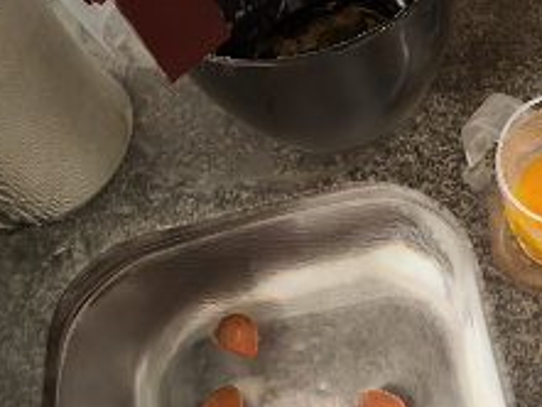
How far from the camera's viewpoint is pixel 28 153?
527mm

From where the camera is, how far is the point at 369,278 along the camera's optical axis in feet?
2.020

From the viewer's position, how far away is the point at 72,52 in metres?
0.554

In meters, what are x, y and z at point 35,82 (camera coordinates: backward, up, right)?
(-0.503, 0.083, -0.159)

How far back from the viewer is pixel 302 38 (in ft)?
1.857

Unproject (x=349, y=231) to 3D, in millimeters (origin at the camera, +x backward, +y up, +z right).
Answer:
(-562, -24, 68)

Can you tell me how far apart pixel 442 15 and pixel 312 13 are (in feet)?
0.631

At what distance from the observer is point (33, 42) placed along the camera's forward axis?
494 millimetres

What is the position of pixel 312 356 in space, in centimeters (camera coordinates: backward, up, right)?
(-62.0, -14.4, 4.1)

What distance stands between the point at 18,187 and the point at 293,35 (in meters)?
0.247

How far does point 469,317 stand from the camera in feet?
1.677

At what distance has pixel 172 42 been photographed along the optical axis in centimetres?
18.8

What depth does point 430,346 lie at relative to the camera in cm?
58.7

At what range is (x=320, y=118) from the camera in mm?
431
